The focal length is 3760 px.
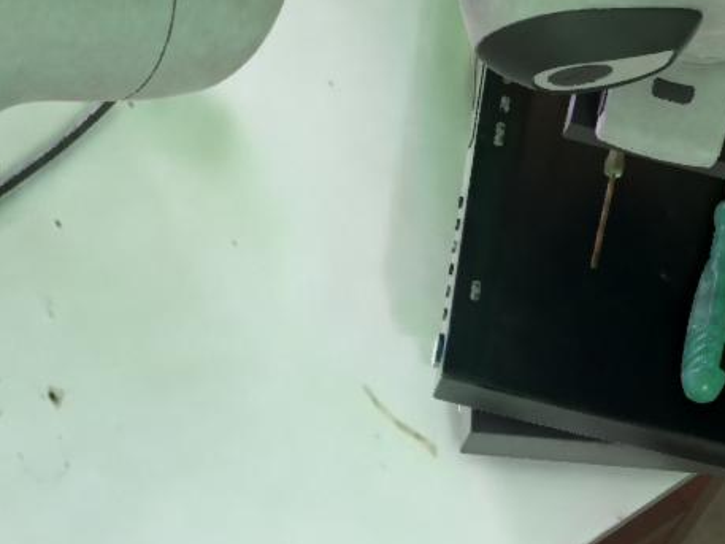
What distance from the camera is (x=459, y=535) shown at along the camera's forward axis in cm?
217.8

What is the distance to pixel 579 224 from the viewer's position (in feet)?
7.08

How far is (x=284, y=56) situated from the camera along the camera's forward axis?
7.478 ft

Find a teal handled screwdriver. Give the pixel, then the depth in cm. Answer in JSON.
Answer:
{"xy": [719, 337], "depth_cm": 211.5}

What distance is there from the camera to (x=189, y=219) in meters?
2.23

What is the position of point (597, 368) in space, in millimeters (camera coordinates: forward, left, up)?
(2127, -133, -55)

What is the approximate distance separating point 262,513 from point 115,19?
59.2cm

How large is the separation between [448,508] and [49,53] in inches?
24.88

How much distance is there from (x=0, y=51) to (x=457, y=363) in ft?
1.84

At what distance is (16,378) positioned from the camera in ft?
7.14

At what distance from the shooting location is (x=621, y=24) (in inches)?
70.93

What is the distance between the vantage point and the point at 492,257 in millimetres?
2143

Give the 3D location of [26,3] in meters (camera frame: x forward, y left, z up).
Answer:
(1.608, 0.143, 0.114)

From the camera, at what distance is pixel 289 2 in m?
2.29
